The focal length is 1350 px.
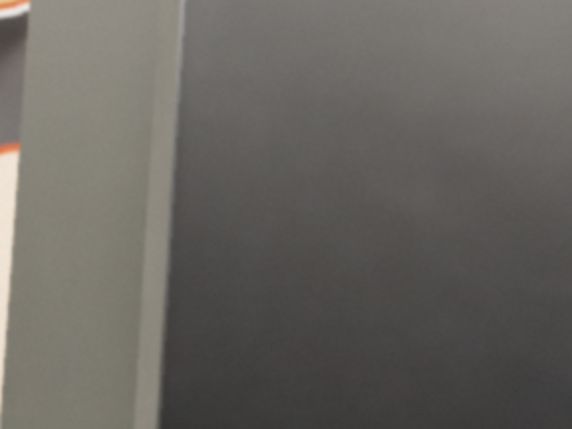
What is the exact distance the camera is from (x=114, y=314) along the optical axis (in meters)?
0.123

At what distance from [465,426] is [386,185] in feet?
0.046

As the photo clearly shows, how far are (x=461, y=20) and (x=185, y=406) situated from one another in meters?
0.027

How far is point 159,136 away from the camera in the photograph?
12.6cm

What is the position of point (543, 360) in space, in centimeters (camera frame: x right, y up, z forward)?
(1.3, -0.8, 7.0)

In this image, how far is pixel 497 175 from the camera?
7.3 centimetres

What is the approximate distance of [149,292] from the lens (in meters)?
0.124

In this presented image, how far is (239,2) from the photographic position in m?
0.082

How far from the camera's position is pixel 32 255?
0.129 metres

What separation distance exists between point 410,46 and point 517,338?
1.8 cm

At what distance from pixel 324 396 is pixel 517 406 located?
11mm

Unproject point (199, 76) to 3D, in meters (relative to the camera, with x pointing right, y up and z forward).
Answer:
(-0.005, 0.008, 0.082)

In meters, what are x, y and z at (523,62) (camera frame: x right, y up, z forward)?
(0.013, 0.008, 0.073)

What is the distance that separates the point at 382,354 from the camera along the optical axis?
0.243ft

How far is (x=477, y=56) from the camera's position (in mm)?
74

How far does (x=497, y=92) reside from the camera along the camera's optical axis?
0.241 ft
